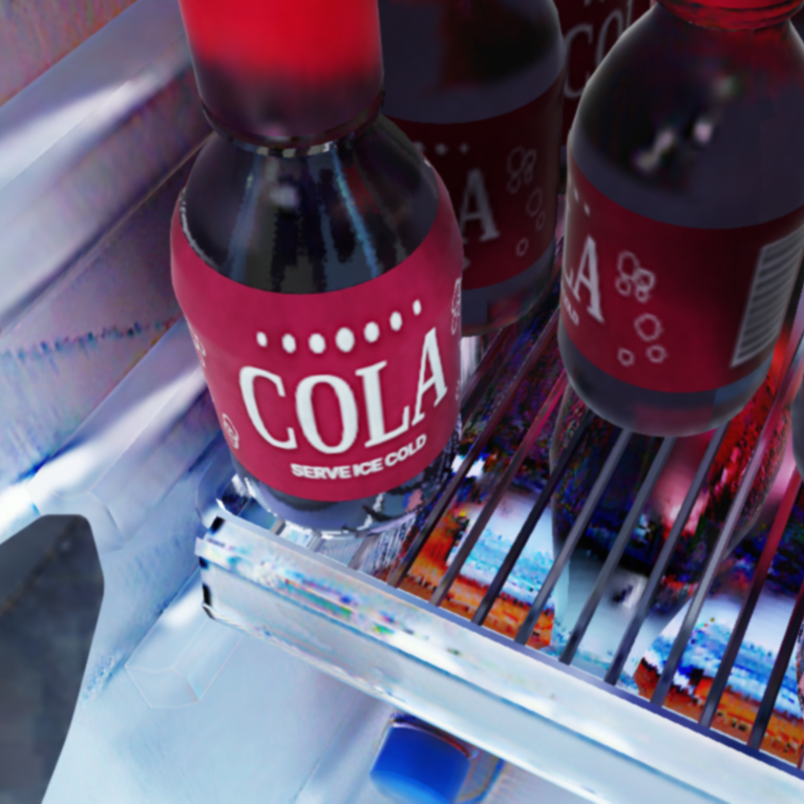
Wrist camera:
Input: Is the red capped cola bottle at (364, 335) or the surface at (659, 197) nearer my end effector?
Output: The red capped cola bottle at (364, 335)
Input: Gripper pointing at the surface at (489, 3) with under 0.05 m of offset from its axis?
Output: Yes
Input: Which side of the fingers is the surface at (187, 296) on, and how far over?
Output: Left: 0.052 m
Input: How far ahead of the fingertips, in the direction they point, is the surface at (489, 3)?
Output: 0.129 m
